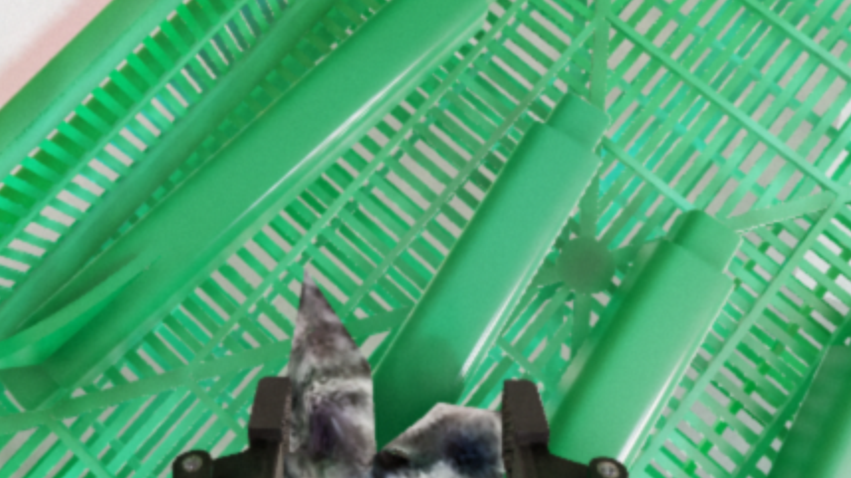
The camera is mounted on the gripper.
**In the left-right direction, how far is the green elongated block at pixel [844, 427] from the fingers (cm)? Reply in plain English.**
From here, 11.8cm right.

**How big a vertical shift, in the gripper's own frame, aims the gripper at the green elongated block at pixel [844, 427] (cm)? Reply in plain English.**
Estimate: 1.2cm down.

